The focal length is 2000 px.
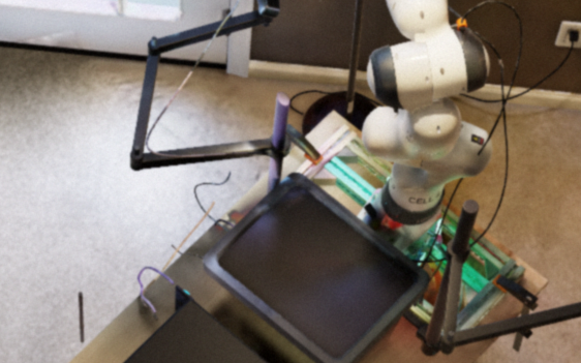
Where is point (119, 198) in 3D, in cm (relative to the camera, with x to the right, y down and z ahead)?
(-43.4, 4.2, 507.0)

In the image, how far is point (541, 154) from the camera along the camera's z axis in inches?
204.51

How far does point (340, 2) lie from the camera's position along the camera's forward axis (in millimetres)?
4938

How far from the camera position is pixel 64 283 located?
494.8cm

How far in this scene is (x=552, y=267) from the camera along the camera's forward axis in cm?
504.2

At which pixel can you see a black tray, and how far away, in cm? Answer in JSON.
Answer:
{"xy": [341, 281], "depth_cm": 391.2}

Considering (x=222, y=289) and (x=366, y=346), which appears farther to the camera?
(x=222, y=289)

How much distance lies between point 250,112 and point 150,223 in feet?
1.37

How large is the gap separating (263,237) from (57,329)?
3.618ft

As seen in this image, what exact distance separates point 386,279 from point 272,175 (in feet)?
1.05

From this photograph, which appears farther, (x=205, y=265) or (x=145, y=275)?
(x=145, y=275)

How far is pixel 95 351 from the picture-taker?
405.9 centimetres

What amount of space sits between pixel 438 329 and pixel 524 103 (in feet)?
4.60

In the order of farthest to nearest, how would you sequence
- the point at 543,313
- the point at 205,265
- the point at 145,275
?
the point at 145,275 > the point at 205,265 > the point at 543,313

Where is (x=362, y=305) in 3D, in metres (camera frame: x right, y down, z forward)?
(0.140, 0.241, 3.890)

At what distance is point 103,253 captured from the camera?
499.3 centimetres

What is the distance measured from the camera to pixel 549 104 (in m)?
5.25

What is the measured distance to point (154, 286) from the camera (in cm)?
413.4
